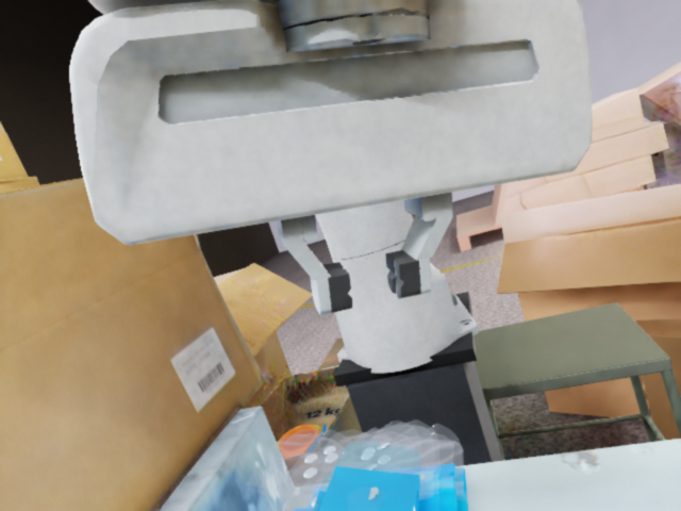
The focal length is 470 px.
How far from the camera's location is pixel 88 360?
0.29m

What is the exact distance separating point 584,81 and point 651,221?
105.7 cm

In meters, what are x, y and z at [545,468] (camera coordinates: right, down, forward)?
(0.146, 0.153, 0.335)

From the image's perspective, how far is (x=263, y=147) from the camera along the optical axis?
0.545ft

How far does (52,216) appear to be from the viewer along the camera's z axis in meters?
0.29

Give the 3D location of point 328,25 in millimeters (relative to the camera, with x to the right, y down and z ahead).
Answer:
(-4, -74, 151)

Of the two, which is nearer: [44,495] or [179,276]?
[44,495]

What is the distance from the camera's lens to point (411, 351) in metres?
0.54

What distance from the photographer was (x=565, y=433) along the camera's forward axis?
1.30m

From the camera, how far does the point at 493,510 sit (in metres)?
0.31

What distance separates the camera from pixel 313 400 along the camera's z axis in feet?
3.64

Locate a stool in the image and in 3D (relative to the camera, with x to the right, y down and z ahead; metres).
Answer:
(626,351), at (0.435, 0.147, 0.714)

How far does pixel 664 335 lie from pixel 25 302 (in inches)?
48.08

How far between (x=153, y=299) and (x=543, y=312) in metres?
1.19

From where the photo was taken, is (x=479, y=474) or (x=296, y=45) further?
(x=479, y=474)

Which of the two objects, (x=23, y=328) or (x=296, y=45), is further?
(x=23, y=328)

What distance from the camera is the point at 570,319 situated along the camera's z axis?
874mm

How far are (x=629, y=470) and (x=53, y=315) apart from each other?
377 mm
